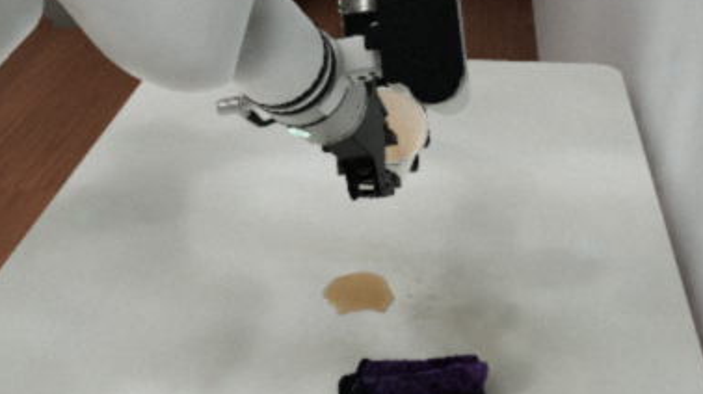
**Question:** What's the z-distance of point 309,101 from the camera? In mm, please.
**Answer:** That's 566 millimeters.

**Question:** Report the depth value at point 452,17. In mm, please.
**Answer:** Maybe 554 millimeters.

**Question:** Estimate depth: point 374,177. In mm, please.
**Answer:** 698 millimeters from the camera.

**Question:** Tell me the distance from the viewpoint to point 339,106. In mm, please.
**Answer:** The camera is 593 millimeters from point 339,106.

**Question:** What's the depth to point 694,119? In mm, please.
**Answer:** Its depth is about 1051 millimeters.

